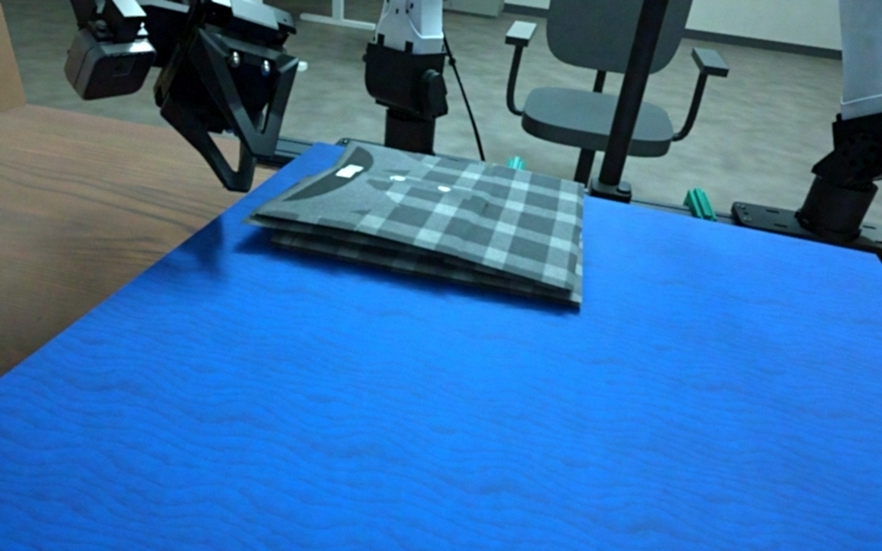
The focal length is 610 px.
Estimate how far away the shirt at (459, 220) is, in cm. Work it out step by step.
True size ≈ 21.4 cm
Endpoints: (288, 188), (582, 243)
Size in pixels = √((582 − 288)² + (243 − 188)²) = 299 px
Distance = focal length × true size / size in pixels = 610 × 21.4 / 299 = 43.7 cm
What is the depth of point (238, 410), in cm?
29.4
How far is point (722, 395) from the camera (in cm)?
33.8
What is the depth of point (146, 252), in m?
0.597
